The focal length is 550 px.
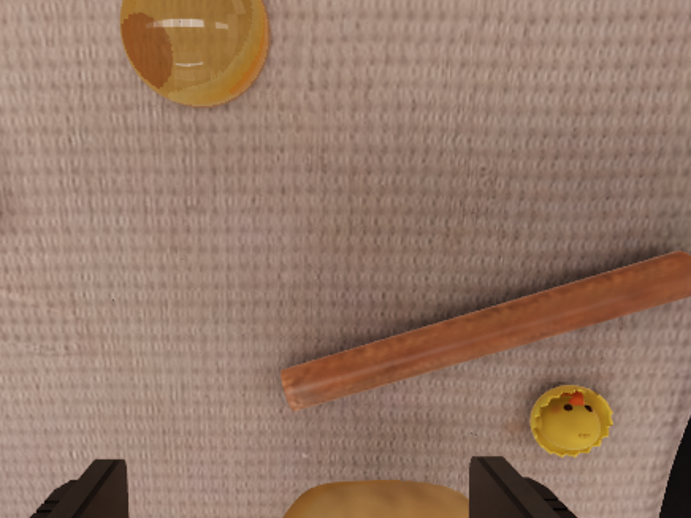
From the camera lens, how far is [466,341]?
0.32m

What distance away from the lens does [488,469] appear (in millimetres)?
129

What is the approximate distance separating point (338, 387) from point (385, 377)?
0.092ft

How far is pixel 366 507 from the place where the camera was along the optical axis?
22.9cm

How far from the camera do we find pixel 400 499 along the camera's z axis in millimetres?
243

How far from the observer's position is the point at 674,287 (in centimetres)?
32.6

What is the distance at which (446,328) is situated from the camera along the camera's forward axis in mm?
329

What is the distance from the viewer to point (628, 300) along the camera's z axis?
1.069 ft

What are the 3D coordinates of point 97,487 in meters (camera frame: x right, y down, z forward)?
(-0.054, 0.049, 0.112)

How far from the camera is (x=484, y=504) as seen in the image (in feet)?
0.43

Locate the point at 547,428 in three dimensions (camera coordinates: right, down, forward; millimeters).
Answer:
(118, 102, 349)
